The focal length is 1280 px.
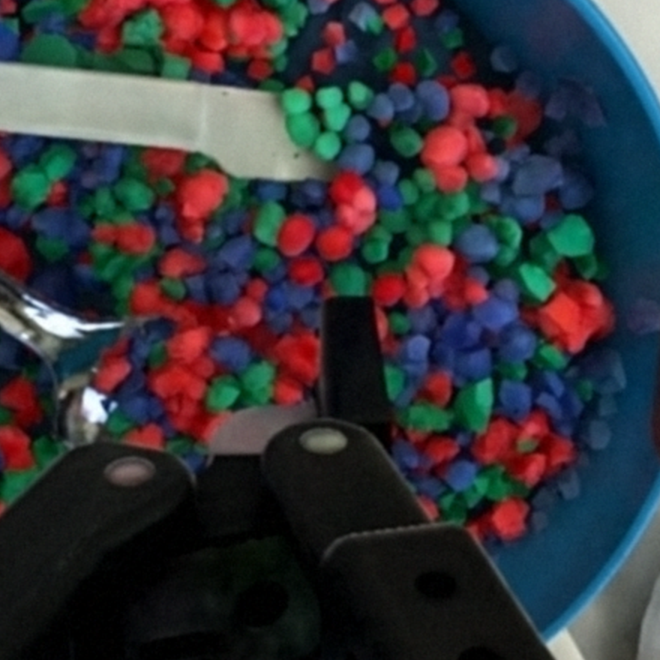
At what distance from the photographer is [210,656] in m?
0.123

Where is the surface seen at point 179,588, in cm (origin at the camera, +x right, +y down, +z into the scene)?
(-1.4, 2.3, 11.9)

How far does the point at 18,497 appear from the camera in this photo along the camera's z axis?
0.114 metres

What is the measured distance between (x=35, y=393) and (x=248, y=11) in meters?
0.089

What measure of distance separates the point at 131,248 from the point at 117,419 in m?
0.033

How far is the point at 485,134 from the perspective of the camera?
235mm

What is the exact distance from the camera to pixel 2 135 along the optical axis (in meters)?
0.230

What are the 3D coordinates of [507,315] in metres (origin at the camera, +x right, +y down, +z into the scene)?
(0.033, -0.003, 0.238)

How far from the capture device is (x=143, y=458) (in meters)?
0.121

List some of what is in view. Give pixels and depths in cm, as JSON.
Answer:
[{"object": "plastic knife", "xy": [35, 92], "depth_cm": 20.3}]

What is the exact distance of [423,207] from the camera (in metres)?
0.233

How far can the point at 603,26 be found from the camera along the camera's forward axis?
0.198m

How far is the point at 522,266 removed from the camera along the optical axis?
0.234 meters
